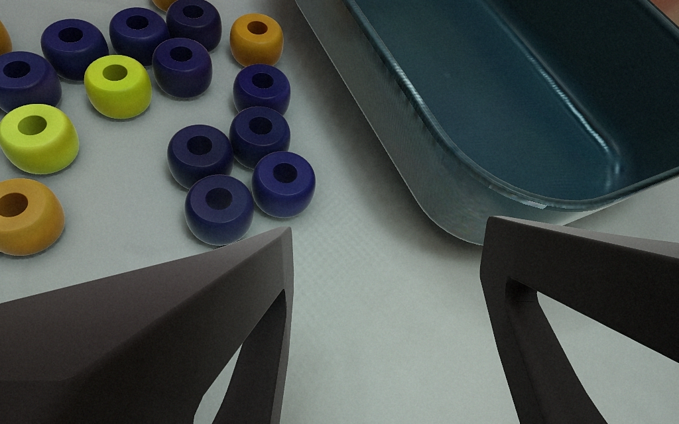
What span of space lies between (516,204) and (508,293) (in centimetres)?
9.6

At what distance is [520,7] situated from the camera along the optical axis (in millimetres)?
309

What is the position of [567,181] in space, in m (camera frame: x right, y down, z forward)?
(0.121, -0.016, 0.254)

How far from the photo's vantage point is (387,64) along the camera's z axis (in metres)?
0.19

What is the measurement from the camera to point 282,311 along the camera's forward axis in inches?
3.43

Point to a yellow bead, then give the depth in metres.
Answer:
(42,136), 0.195 metres

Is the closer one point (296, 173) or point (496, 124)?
point (296, 173)

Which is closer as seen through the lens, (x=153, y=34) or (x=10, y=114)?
(x=10, y=114)

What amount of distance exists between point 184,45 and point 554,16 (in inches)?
8.58

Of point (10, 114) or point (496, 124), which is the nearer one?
point (10, 114)

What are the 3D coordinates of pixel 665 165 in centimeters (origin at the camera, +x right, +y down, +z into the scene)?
(16.3, -2.3, 23.9)

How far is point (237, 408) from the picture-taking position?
0.07 meters

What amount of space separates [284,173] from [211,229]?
4.5cm

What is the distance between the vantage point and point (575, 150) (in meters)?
0.27

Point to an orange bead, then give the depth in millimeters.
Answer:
(264, 34), 250 millimeters

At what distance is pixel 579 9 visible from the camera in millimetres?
278

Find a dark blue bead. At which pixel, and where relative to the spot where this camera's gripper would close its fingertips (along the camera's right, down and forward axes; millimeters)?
(180, 67), offset (-86, -77, 128)

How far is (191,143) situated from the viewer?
0.21 m

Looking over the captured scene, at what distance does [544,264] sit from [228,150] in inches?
6.44

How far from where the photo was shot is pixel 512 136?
0.26 meters
